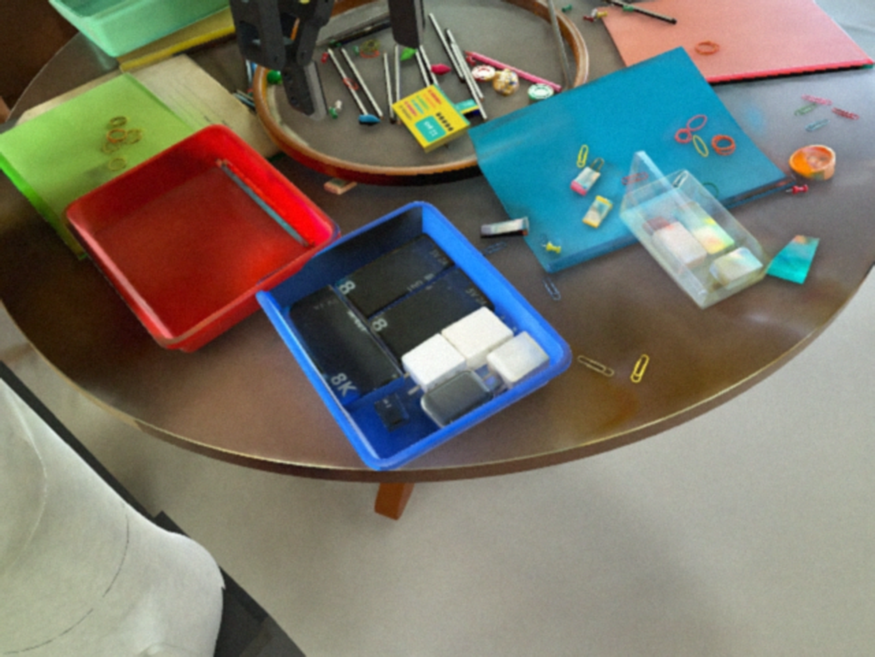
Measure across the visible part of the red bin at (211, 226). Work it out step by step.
Real size ~ 21.7 cm
Edge pixels: (117, 293), (274, 167)
Size in the image = sqrt((274 - 117)**2 + (293 - 167)**2) = 201 px
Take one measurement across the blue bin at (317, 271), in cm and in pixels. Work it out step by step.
Real size ~ 20.7 cm
Edge pixels: (318, 392), (500, 273)
Size in the image = sqrt((500 - 318)**2 + (392 - 273)**2) = 217 px
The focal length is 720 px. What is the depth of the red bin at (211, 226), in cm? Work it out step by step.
Depth = focal length * real size / size in the image = 720 * 21.7 / 201 = 77.7 cm
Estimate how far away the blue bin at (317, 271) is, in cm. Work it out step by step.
Depth = focal length * real size / size in the image = 720 * 20.7 / 217 = 68.7 cm
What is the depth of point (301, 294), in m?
0.742
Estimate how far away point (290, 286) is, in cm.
73.0
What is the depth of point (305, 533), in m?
1.357
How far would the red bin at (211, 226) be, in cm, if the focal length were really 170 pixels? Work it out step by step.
Depth = focal length * real size / size in the image = 170 * 21.7 / 201 = 18.4 cm
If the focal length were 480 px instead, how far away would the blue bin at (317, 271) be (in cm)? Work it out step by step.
Depth = focal length * real size / size in the image = 480 * 20.7 / 217 = 45.8 cm
